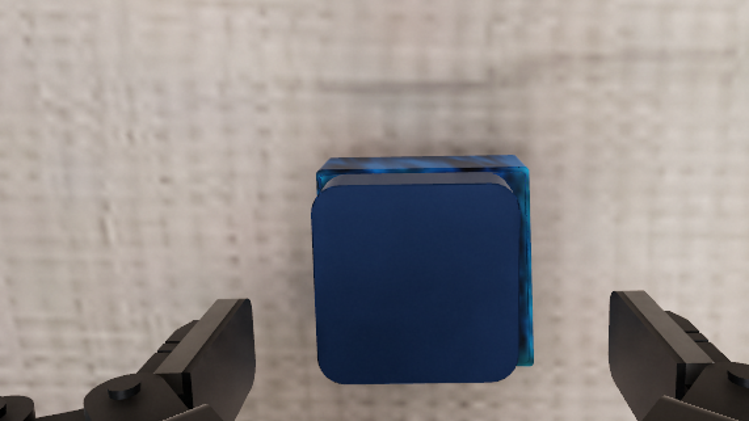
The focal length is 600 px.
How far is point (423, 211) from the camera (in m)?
0.166
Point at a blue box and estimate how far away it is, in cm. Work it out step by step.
Position in the image: (426, 293)
Opposite edges: (419, 156), (424, 384)
Span in pixels = sqrt((424 - 419)**2 + (384 - 156)**2) = 228 px
Physical span ~ 6.8 cm
Distance from the camera = focal length * physical span / span in pixels = 600 * 6.8 / 228 = 17.9 cm
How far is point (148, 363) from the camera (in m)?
0.116
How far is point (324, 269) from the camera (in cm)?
16.8
